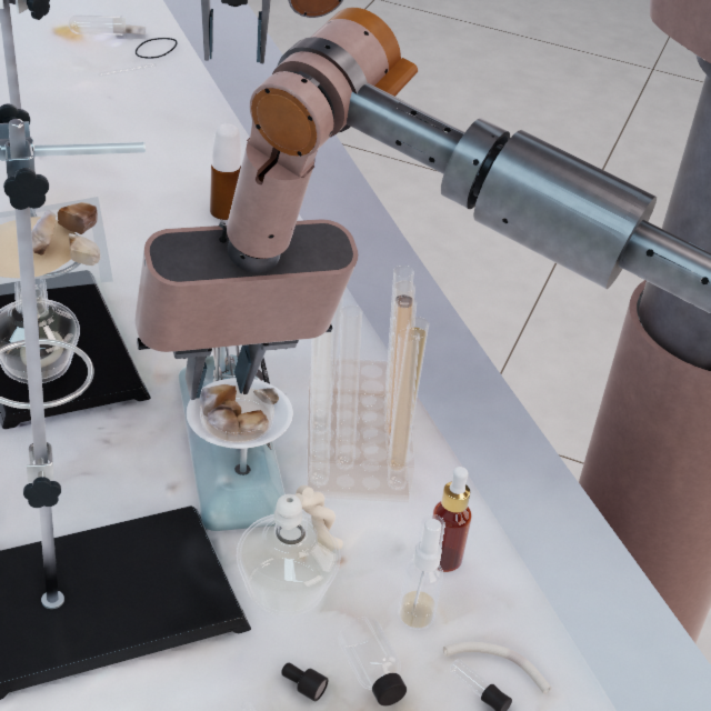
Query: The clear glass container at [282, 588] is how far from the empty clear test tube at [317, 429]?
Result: 151 millimetres
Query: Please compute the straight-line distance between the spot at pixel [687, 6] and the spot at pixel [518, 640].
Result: 515 millimetres
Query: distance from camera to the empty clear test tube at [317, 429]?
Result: 1062 millimetres
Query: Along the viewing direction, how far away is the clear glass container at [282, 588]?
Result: 962 millimetres
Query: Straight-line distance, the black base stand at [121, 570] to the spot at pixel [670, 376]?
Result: 534 millimetres
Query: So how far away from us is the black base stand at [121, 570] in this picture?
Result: 1001 millimetres
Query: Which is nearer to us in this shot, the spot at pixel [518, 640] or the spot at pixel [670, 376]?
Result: The spot at pixel [518, 640]
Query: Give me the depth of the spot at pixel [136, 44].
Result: 1703 millimetres
